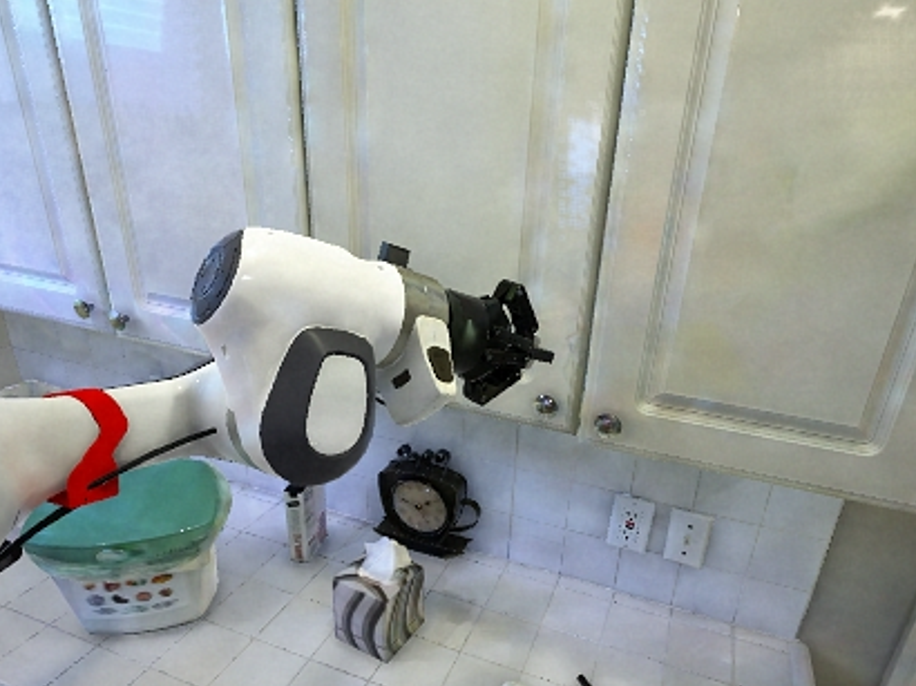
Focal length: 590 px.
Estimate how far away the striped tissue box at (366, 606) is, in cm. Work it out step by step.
Actual size: about 15.4 cm
Edge pixels: (333, 606), (423, 606)
Size in the image = 423 - 333 = 90 px
Depth = focal length * actual size / size in the image = 590 * 15.4 / 90 = 101.0 cm
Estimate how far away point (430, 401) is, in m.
0.463
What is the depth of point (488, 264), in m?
0.688
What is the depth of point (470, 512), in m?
1.225
